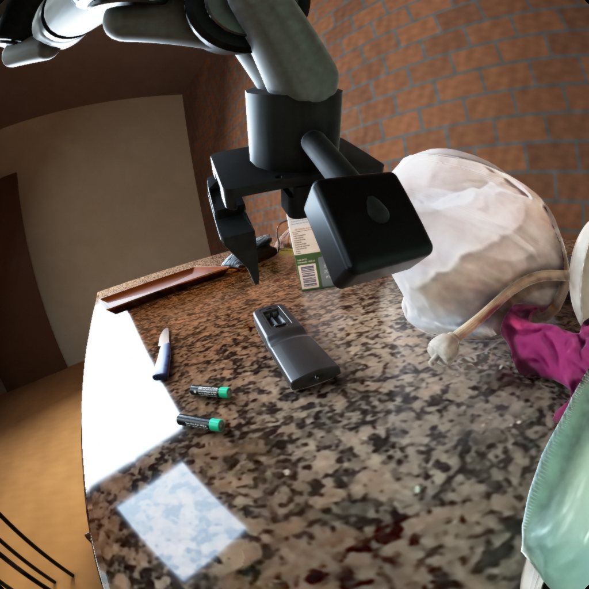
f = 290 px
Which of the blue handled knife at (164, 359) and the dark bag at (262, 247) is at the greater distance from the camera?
The dark bag

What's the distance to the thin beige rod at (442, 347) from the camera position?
19.7cm

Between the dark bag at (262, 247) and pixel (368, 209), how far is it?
94.1cm

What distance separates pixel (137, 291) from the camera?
89.8cm

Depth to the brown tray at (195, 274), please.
98.7cm

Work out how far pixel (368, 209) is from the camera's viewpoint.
10.3cm

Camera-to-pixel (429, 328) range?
27.7cm

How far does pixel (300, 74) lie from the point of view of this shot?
10.4cm

